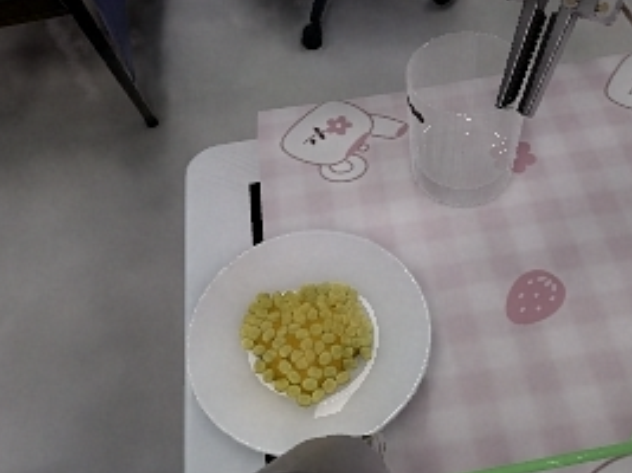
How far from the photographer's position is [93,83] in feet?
6.025

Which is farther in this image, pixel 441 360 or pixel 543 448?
pixel 441 360

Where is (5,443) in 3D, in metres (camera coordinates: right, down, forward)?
(-0.555, 0.371, 1.297)

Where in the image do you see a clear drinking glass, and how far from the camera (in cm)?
[474,140], 43.1 cm

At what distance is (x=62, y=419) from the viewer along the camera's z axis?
1.308 m

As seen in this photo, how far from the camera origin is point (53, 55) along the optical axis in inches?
75.83

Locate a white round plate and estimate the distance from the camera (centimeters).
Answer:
(379, 299), 45.4 centimeters

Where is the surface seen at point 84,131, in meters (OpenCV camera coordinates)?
(-0.572, -0.263, 1.738)

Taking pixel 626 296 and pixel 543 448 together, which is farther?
pixel 626 296

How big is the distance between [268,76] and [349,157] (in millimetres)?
1288

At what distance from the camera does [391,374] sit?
1.381ft

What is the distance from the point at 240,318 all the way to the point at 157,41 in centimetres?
161.0

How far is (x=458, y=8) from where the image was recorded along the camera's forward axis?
6.011 ft

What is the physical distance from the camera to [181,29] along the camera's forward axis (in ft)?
6.313

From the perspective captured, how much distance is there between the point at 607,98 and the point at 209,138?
1.239 meters

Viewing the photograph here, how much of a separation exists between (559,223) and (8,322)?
49.74 inches

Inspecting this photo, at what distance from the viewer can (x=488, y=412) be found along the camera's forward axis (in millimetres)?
409

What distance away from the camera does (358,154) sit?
1.764 ft
